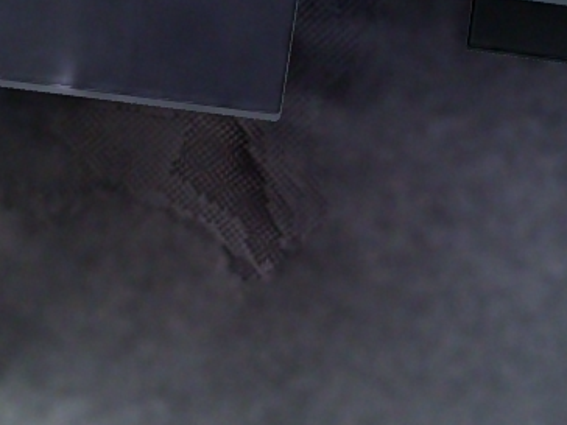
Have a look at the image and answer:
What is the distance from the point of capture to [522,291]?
1.03 m

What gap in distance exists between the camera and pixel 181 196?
3.415 ft

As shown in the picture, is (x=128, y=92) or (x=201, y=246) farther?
(x=201, y=246)

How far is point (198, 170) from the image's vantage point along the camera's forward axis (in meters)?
1.04

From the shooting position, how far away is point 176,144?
1.05 m

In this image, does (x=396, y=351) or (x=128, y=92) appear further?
(x=396, y=351)

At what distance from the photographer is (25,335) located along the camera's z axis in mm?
1026

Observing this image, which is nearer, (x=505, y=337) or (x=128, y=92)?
(x=128, y=92)

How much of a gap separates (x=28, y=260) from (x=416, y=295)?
1.103 ft

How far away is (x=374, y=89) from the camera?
105.3 cm

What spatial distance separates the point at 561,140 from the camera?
1.05 meters

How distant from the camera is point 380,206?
3.412ft

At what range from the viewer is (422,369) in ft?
3.35

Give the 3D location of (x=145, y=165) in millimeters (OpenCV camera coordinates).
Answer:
(-120, -41, 1045)

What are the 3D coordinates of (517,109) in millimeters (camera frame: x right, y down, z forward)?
(207, -91, 1051)

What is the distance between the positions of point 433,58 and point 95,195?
32.1cm

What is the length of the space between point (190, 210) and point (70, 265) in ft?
0.37

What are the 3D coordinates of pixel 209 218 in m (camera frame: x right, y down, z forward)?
(-0.064, 0.005, 1.039)

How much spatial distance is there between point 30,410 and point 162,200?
0.694ft

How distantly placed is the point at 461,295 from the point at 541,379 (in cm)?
9.9

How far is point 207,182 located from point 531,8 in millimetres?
313
